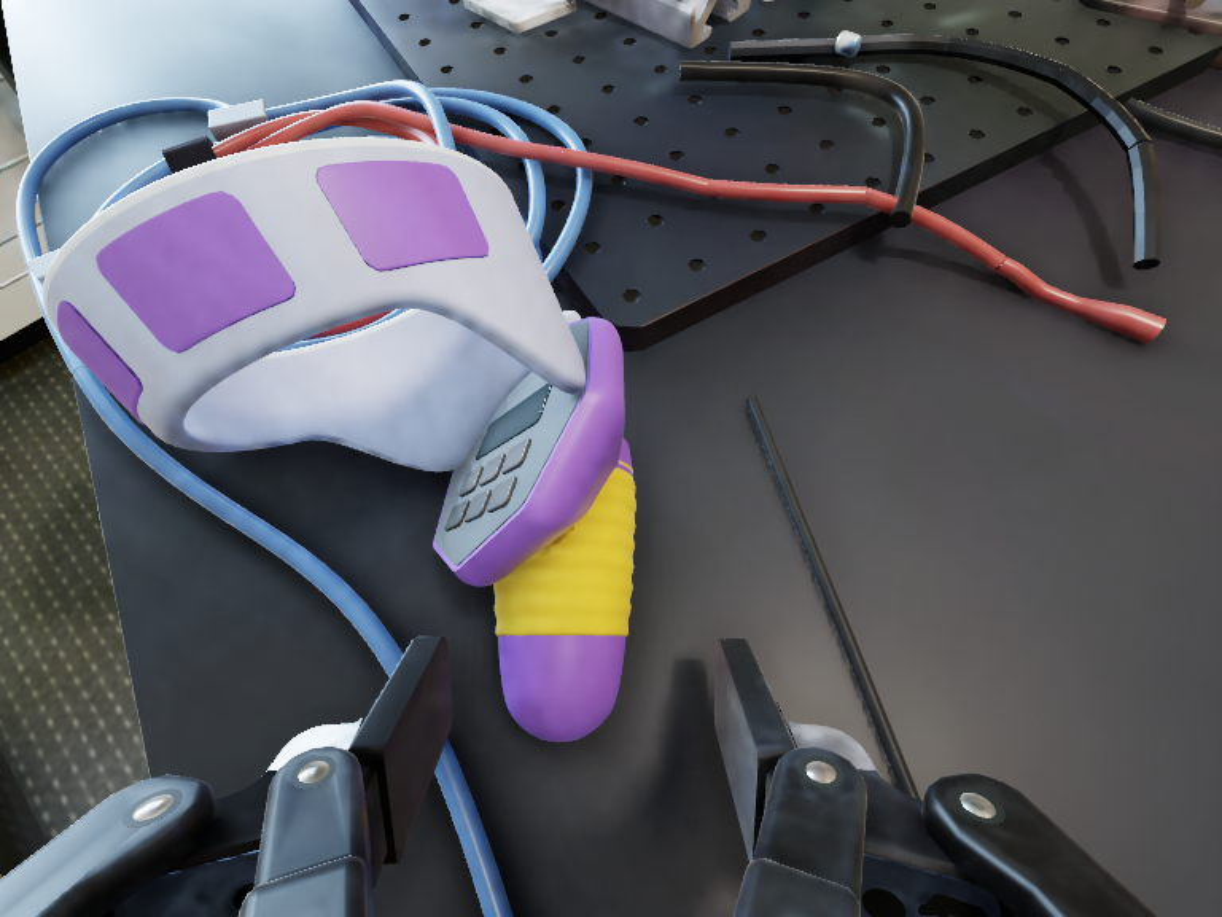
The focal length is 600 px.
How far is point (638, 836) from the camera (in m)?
0.136
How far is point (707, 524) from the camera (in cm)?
17.1
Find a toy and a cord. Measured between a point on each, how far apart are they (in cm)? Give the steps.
Toy: pixel (284, 261), depth ≈ 8.9 cm
Cord: pixel (1015, 58), depth ≈ 23.2 cm
Gap in the image plane ≈ 23.9 cm
Depth gap = 23.2 - 8.9 = 14.3 cm
Distance = sqrt(gap in the image plane^2 + depth gap^2) = sqrt(23.9^2 + 14.3^2) = 27.9 cm
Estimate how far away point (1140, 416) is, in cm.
18.3
